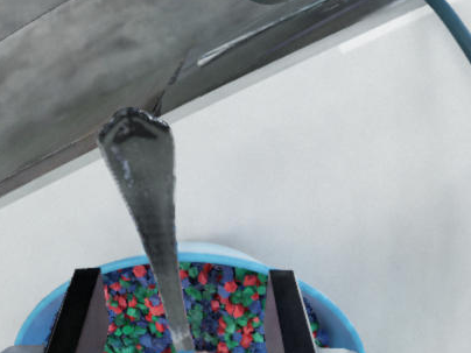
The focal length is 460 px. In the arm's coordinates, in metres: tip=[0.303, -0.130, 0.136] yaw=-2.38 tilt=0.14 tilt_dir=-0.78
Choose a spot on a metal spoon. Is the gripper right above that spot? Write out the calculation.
Metal spoon: at (143, 164)
Where the gripper would land: (192, 160)
Error right in the image ≈ -0.014 m
Error up in the image ≈ 0.024 m
Image right, in the arm's axes = (cos(yaw), sin(yaw)) = (cos(-2.38), sin(-2.38)) = (-0.724, -0.690)
Image up, in the arm's axes = (-sin(yaw), cos(yaw)) = (0.690, -0.724)
Move = error right · image right + error up · image up = -0.014 · (-0.724, -0.690) + 0.024 · (0.690, -0.724) = (0.027, -0.008) m
Target = tip + move = (0.303, -0.130) + (0.027, -0.008) = (0.330, -0.138) m
Distance to move = √(0.027² + (-0.008)²) = 0.028 m
Lined up (within 0.02 m)? 0.028 ≥ 0.02, so no
